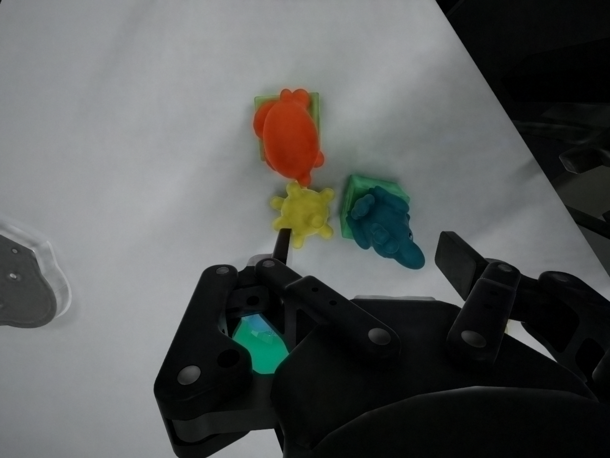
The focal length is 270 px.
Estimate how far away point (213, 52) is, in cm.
26.3
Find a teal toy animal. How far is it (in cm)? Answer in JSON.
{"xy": [376, 227], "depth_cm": 20.9}
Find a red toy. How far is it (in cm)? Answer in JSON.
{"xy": [287, 122], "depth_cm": 16.5}
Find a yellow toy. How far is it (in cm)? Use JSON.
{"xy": [299, 213], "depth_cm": 27.1}
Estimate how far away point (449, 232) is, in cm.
15.2
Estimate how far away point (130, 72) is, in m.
0.274
